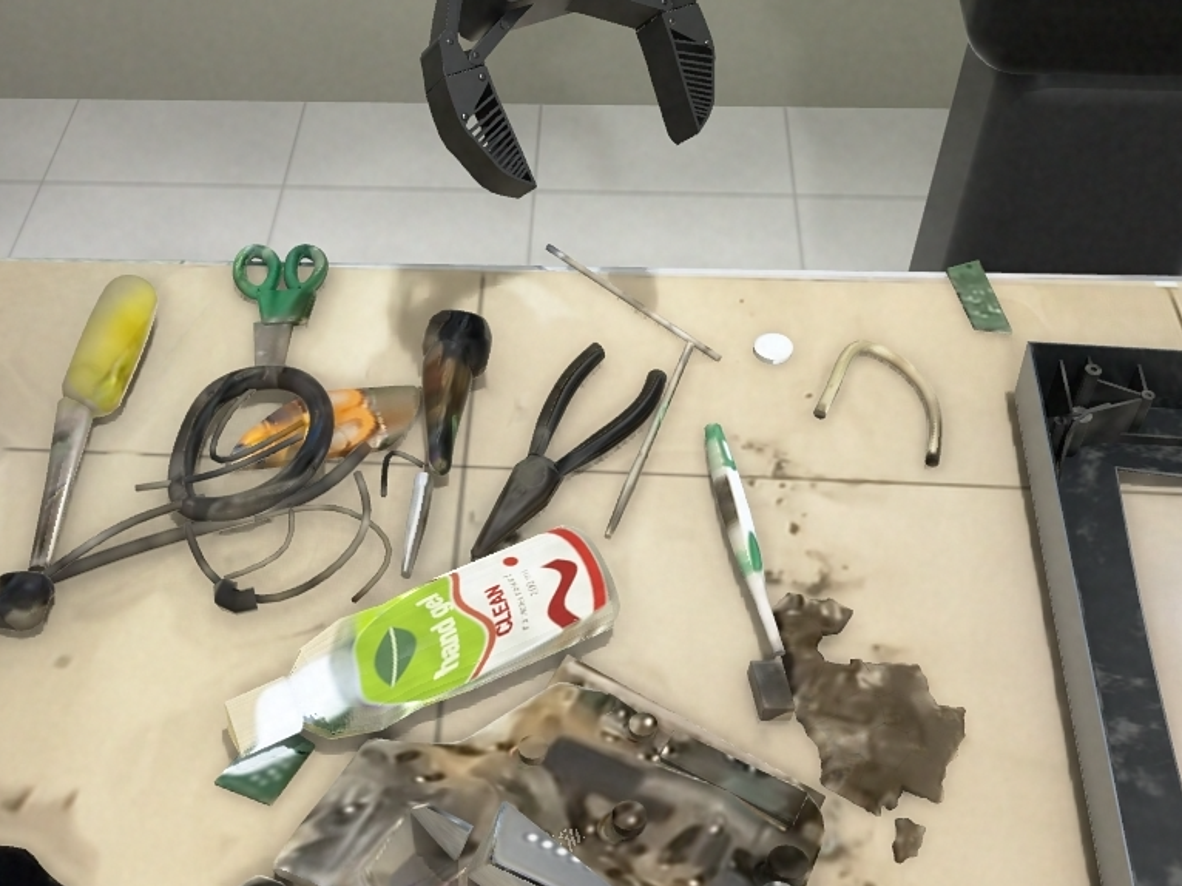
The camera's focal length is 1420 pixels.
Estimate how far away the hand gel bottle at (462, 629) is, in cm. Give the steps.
Real span ≈ 15.5 cm
Opposite edges: (299, 700), (607, 568)
Span in the image = √((607 - 299)² + (700 - 568)²) = 335 px
Depth = focal length · real span / span in the image = 1420 · 15.5 / 335 = 65.7 cm
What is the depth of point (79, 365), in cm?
78.3
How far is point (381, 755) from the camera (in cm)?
63.3
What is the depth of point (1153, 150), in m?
0.994
